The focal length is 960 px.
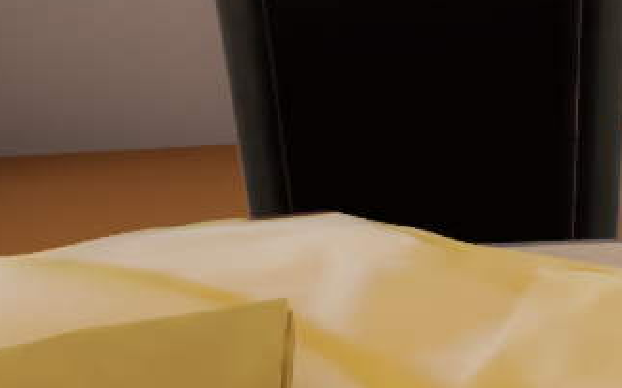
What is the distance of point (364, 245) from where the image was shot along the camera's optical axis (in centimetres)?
26.5

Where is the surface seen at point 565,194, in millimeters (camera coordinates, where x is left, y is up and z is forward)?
(-134, 0, 503)

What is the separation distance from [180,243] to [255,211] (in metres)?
0.259

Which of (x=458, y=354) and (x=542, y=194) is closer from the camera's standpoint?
(x=458, y=354)

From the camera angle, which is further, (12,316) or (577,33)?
(577,33)

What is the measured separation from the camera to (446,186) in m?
0.506

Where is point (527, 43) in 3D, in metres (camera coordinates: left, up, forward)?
(-0.105, 0.073, 0.461)

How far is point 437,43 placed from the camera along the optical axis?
18.33 inches

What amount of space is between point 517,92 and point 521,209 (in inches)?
2.70

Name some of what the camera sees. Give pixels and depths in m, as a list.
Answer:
- small yellow fabric band [142,373]: 0.161 m

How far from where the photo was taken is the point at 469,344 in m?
0.196

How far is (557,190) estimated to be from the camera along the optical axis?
0.502 m

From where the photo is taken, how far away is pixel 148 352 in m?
0.168

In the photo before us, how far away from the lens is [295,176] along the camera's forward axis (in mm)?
513

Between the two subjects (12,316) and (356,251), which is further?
(356,251)

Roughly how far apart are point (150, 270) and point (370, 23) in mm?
248

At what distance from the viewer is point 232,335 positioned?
0.553 ft

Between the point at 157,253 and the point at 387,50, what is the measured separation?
0.769ft
